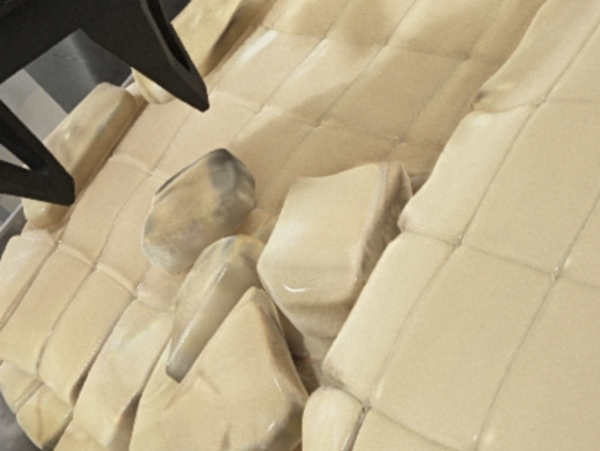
| depth to the point at (552,163) | 0.314 m |
| closer one (the point at (451,256), the point at (580,379)) | the point at (580,379) |
| line length the point at (572,435) to the point at (451,256) | 0.079 m |
| the point at (572,435) distance from viewpoint | 0.259 m |
| the point at (207,232) vs the point at (434,426) farther | the point at (207,232) |
| Euclidean distance the point at (211,406) to the point at (580,379) | 0.158 m |
